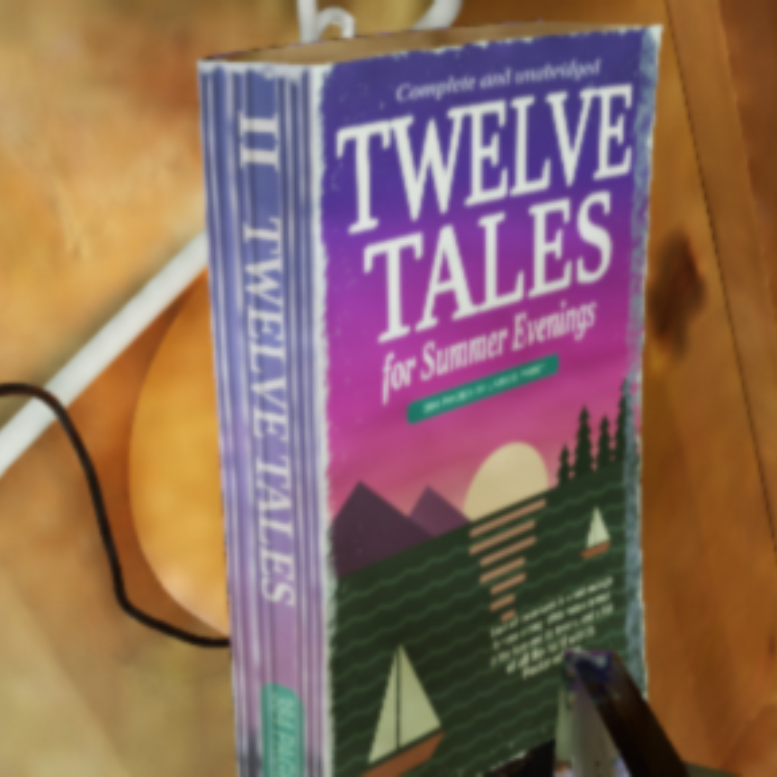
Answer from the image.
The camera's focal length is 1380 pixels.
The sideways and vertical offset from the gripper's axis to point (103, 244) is 0.036 m to the left and 0.042 m up.
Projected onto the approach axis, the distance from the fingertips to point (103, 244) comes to 0.124 m.
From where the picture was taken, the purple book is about 0.274 m away.
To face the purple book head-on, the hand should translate 0.023 m to the right and 0.017 m up.
